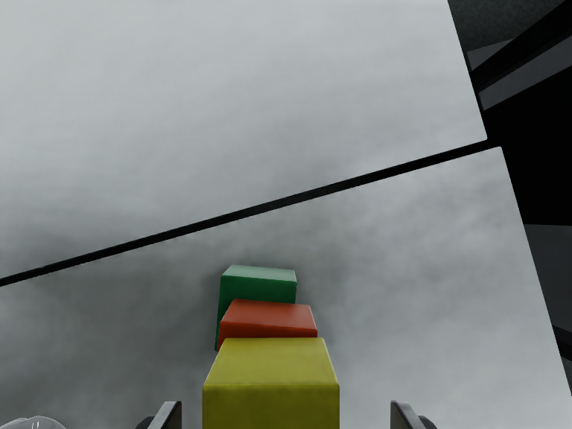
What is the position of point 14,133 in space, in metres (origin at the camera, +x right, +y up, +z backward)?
(-0.212, 0.063, -0.272)

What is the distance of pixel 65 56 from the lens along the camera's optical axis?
27.2cm

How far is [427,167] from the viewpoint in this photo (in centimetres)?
27.5

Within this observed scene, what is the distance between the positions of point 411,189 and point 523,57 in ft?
1.070

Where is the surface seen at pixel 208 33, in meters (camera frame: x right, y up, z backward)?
(-0.061, 0.143, -0.274)

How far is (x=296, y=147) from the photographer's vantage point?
0.274 m

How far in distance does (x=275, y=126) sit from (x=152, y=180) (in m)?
0.106

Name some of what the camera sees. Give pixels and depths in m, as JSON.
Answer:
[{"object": "green cube", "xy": [267, 288], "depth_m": 0.224}, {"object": "red cube", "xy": [298, 322], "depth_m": 0.184}]

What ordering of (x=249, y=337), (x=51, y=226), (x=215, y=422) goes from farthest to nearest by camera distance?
(x=51, y=226), (x=249, y=337), (x=215, y=422)

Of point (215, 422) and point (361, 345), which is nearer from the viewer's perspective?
point (215, 422)

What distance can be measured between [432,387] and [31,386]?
0.315 m

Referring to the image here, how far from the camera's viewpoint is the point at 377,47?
275mm

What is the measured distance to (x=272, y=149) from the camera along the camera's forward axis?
10.79 inches

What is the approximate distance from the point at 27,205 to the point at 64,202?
0.028 metres

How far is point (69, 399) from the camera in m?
0.272

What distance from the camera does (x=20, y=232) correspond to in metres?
0.272

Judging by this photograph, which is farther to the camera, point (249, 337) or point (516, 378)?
point (516, 378)

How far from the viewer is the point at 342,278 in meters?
0.274
